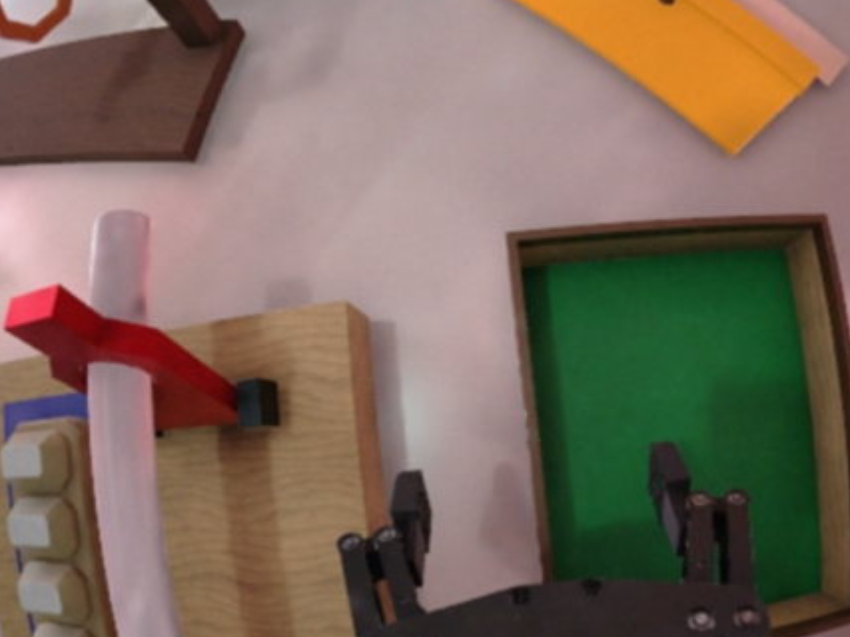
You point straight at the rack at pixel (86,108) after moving 25.5 cm to the left and 12.8 cm up.
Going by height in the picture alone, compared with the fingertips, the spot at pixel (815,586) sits lower.
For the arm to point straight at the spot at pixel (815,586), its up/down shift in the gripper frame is 8.6 cm down.
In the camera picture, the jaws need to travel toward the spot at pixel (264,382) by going up.
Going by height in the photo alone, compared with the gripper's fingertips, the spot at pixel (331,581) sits lower.
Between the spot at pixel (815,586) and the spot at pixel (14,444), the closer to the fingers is the spot at pixel (815,586).
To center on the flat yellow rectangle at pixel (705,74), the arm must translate right.
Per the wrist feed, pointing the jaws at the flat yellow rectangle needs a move up.
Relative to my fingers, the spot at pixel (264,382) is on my left.
